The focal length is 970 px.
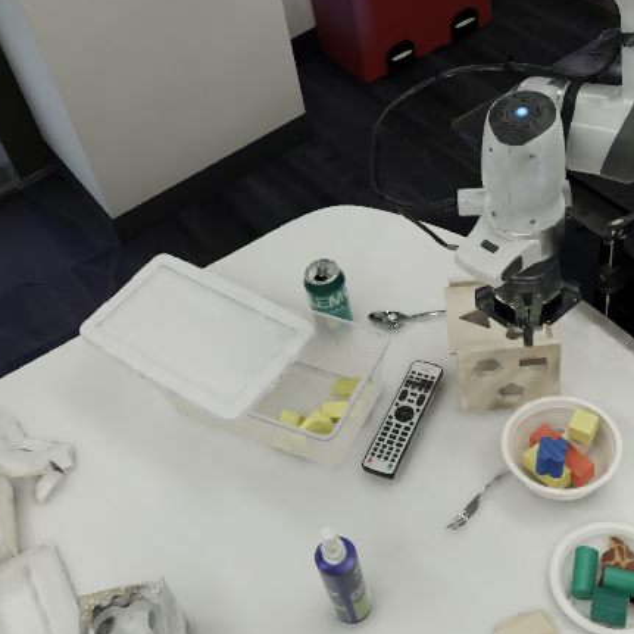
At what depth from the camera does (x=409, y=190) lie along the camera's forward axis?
2.893 metres

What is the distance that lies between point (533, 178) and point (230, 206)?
81.15 inches

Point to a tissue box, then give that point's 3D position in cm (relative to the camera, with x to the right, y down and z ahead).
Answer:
[137, 627], at (-21.6, 37.4, 117.6)

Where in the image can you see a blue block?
[549,446]

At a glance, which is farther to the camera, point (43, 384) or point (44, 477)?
point (43, 384)

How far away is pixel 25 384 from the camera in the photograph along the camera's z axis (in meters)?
1.610

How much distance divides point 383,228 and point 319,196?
4.129 feet

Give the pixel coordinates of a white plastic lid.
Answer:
[236, 327]

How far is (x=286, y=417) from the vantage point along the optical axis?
1442mm

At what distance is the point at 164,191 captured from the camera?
2.922 m

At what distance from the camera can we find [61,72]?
2.516 m

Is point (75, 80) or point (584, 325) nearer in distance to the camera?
point (584, 325)

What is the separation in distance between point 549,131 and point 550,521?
1.829 ft

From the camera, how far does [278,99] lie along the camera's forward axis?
2.978 m

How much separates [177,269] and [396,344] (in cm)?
36.7

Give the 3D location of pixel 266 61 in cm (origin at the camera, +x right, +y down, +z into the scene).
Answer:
(-14.8, -76.0, 287.1)

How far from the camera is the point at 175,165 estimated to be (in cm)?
289.7

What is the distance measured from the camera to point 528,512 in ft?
4.263

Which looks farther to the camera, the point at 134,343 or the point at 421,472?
the point at 134,343

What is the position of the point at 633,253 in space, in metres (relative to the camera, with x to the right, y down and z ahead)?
(0.449, -0.090, 1.385)
